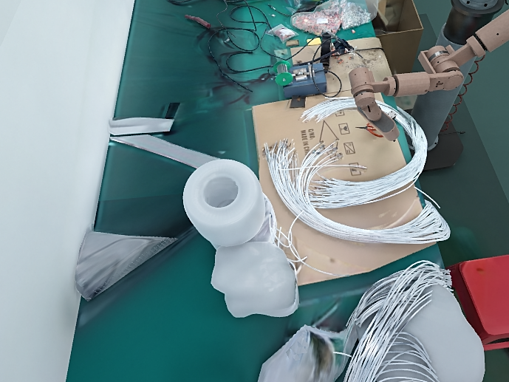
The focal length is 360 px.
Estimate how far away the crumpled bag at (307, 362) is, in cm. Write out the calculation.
Real size ≈ 23.0 cm
Edges: (264, 362), (347, 362)
Size in the image = 347 - 264 = 83 px
Distance = focal length * real size / size in the image = 360 * 23.0 / 83 = 99.8 cm
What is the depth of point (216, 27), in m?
1.866
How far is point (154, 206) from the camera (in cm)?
136.8
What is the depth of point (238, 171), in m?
1.034
